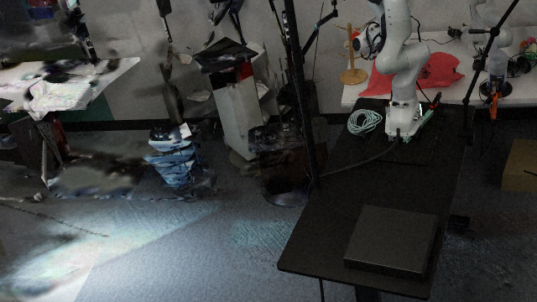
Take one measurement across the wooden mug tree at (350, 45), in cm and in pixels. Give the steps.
Real size ≈ 36.1 cm
Endpoints: (348, 22), (354, 84)
Apparent size = √((354 − 348)² + (84 − 22)²) = 62 px
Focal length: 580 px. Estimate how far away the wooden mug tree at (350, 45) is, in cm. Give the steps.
Distance from the camera = focal length × real size / apparent size = 580 × 36.1 / 62 = 337.7 cm
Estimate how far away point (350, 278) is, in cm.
221.0
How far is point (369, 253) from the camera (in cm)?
221.2
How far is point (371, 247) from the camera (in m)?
2.237
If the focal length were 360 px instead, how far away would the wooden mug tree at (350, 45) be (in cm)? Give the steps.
Distance from the camera = focal length × real size / apparent size = 360 × 36.1 / 62 = 209.6 cm
